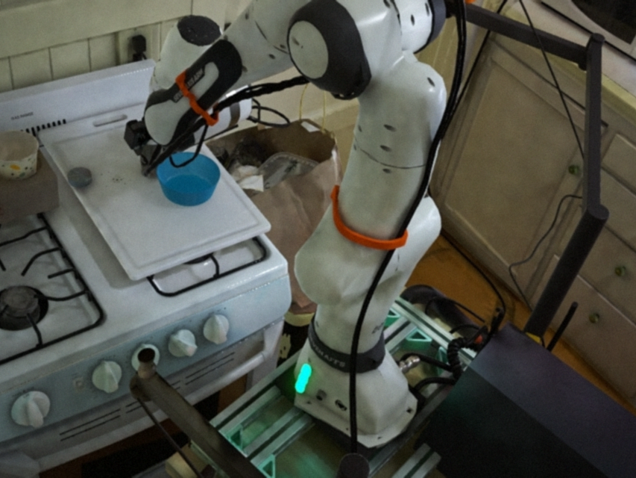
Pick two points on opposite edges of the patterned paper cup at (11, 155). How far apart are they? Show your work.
Actual size ≈ 9.6 cm
Opposite edges: (11, 129), (11, 180)
Apparent size = 180 - 129 = 51 px
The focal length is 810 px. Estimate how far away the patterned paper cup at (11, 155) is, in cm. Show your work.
Depth = focal length · actual size / apparent size = 810 · 9.6 / 51 = 152.5 cm
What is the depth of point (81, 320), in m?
1.42
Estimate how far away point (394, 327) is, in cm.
153.6
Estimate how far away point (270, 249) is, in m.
1.57
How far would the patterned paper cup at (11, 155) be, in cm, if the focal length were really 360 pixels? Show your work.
Depth = focal length · actual size / apparent size = 360 · 9.6 / 51 = 67.8 cm
